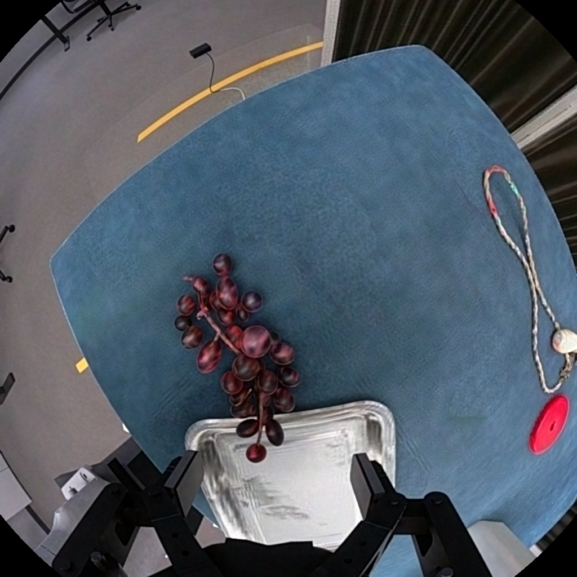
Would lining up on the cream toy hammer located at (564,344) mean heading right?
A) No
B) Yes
B)
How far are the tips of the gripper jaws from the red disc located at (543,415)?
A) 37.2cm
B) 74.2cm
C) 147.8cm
A)
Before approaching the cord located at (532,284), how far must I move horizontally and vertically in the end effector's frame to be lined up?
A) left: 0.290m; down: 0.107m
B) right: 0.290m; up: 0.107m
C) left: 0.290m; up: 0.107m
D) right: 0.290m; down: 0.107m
B)
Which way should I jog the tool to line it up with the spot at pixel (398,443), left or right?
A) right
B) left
A)
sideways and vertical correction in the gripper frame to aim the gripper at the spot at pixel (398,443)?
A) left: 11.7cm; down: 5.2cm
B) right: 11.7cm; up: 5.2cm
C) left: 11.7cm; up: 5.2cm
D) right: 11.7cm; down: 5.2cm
D)
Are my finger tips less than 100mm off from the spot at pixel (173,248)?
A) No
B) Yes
A)
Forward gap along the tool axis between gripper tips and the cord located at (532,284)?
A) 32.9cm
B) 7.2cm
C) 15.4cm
B)
